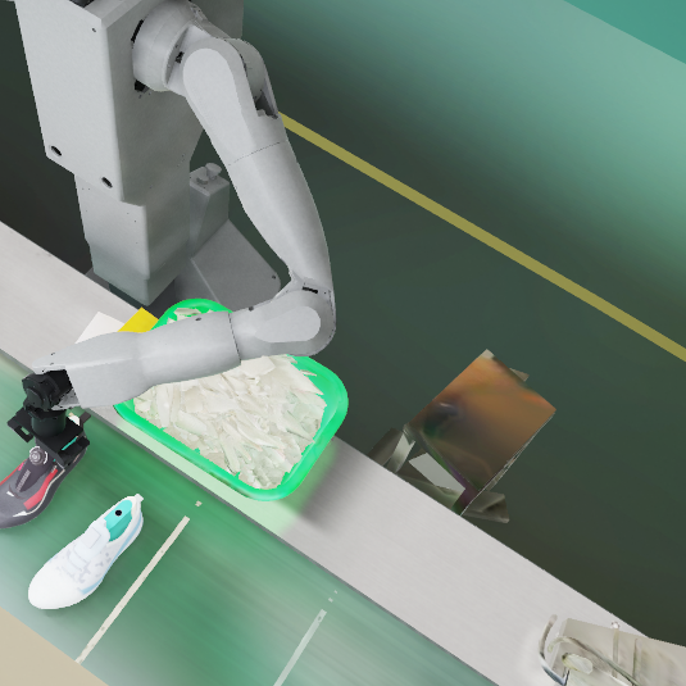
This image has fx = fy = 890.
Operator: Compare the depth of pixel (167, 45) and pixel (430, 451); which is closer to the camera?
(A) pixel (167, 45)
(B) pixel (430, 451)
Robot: A
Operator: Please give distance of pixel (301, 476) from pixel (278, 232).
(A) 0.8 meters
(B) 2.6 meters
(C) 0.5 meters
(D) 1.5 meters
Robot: C
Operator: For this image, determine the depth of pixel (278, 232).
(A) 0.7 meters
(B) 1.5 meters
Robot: B
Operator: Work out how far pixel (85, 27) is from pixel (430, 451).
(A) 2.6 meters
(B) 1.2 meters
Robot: B
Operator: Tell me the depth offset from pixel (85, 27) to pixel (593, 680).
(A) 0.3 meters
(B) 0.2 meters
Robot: B
